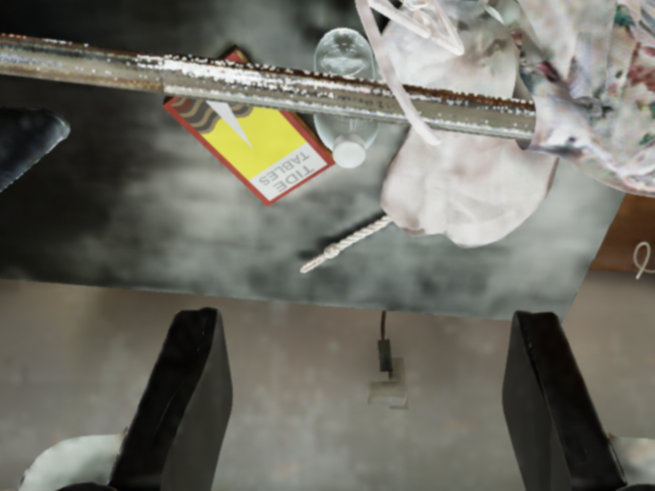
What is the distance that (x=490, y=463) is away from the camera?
120.9 centimetres

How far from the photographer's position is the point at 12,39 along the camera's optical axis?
33.4cm

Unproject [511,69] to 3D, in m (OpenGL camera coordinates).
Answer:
(0.198, 0.189, -0.751)

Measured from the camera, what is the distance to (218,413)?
11.6 centimetres

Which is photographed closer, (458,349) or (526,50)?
(526,50)

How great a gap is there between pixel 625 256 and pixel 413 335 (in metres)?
0.554

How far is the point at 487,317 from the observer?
105.5 centimetres

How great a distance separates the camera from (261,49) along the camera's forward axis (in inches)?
30.46

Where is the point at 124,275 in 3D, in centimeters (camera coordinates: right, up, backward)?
(-28.1, -4.2, -99.7)

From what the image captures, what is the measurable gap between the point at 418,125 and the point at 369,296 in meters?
0.690

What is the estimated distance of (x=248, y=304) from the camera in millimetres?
1461

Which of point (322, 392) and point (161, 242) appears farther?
point (322, 392)

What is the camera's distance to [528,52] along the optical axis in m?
0.392

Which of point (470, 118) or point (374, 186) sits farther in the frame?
point (374, 186)

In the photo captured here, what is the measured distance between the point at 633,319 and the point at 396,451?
644 mm

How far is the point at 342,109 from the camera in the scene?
34.5cm

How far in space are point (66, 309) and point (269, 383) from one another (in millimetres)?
442

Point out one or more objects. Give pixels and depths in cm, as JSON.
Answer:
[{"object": "floral cloth", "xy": [575, 62], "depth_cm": 35.7}, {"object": "white rope", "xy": [414, 0], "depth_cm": 57.9}]
